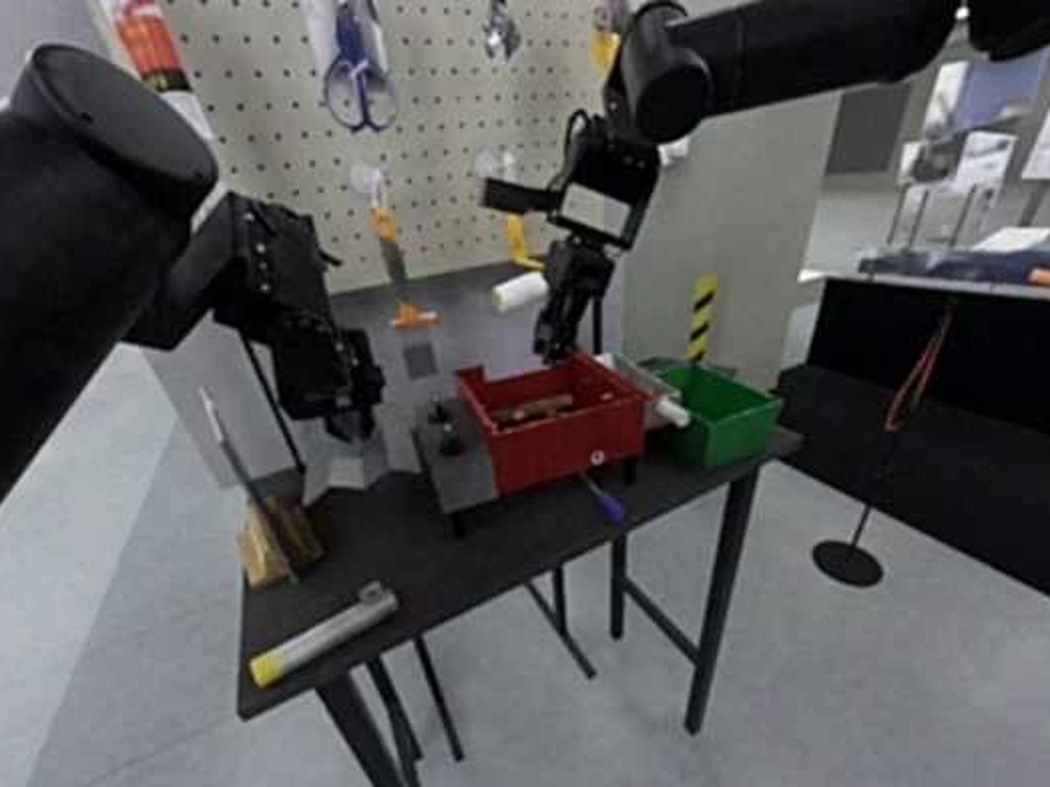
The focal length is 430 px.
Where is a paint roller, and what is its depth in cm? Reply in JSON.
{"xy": [512, 290], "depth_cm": 63.9}
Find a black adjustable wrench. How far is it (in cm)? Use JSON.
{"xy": [506, 37], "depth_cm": 50.2}
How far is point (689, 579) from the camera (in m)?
1.48
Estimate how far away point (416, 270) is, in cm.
64.5
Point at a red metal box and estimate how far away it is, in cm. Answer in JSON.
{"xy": [539, 446], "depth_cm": 50.4}
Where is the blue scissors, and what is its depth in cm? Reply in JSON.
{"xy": [358, 49], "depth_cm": 44.5}
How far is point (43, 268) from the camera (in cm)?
13.6
